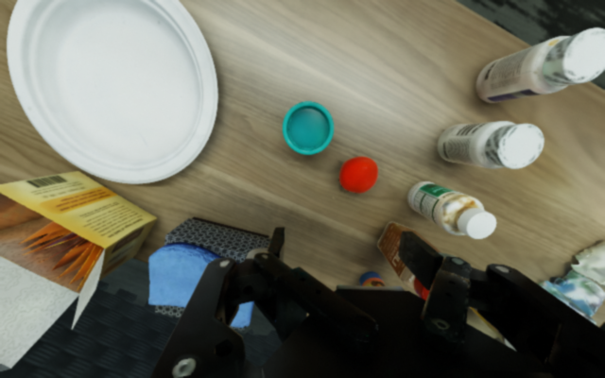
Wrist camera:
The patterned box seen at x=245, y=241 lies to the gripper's left.
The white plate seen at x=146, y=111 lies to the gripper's left.
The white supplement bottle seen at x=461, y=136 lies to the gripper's right.
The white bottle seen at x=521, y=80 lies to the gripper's right.
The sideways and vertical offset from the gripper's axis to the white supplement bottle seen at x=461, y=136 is 142 mm to the right and 74 mm up.
